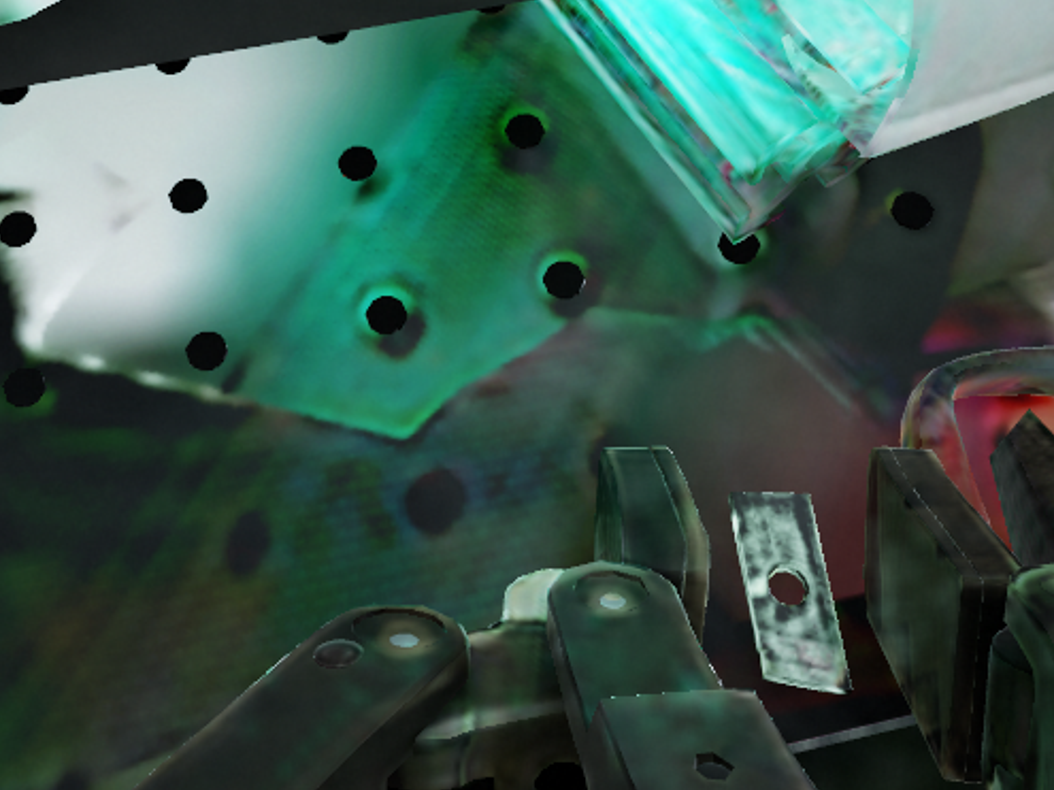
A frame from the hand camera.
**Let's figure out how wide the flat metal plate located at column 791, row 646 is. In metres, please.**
0.010 metres

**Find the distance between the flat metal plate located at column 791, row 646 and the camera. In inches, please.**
6.4 inches

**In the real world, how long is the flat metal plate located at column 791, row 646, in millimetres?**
24 millimetres

